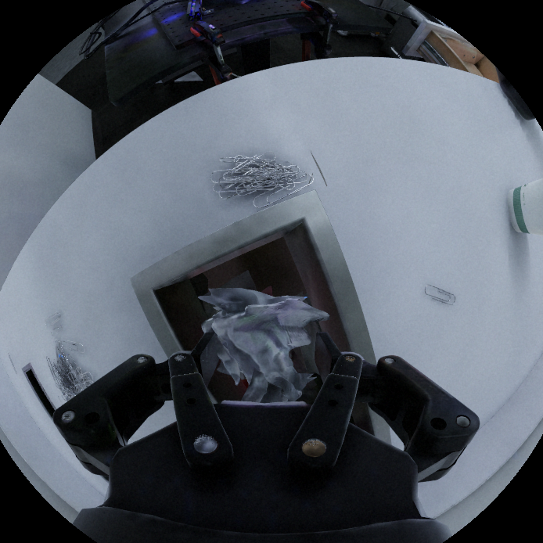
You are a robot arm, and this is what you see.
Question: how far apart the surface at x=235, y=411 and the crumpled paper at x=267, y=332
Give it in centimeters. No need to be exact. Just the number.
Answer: 5

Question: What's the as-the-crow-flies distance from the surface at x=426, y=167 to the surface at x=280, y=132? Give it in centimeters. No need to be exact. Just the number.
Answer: 14

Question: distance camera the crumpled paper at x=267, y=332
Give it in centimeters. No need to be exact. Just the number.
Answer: 11

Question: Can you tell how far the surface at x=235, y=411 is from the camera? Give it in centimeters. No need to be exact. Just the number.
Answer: 6

